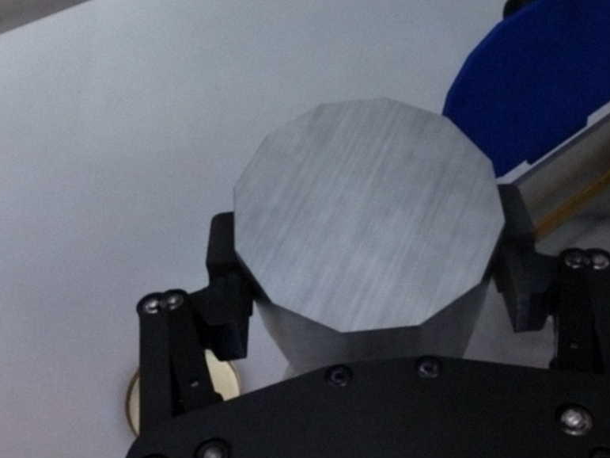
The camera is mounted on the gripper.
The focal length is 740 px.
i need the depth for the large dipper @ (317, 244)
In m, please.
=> about 0.157 m
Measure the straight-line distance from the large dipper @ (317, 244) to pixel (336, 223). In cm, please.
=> about 0.6 cm
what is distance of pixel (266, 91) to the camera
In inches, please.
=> about 21.2 in
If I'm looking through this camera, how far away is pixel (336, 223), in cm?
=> about 15.9 cm
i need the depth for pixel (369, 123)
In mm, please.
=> about 171 mm
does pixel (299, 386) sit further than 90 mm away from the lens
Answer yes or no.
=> yes
